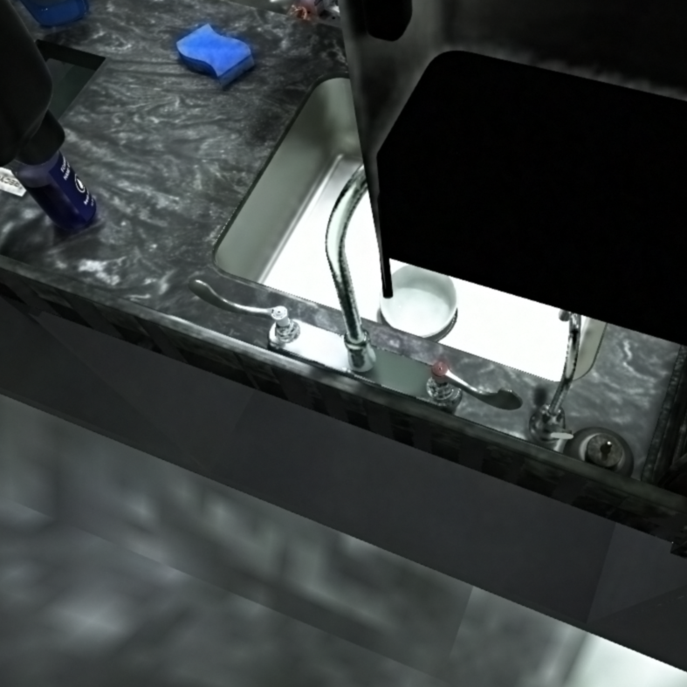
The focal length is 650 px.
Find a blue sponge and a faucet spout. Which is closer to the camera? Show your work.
Blue sponge: at (192, 49), depth ≈ 100.0 cm
Faucet spout: at (357, 187), depth ≈ 53.8 cm
Compare the depths: 53.8 < 100.0
Closer: faucet spout
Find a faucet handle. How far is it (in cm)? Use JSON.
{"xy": [504, 401], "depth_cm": 67.7}
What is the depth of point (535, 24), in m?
0.443
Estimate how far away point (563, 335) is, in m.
0.959
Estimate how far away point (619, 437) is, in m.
0.729
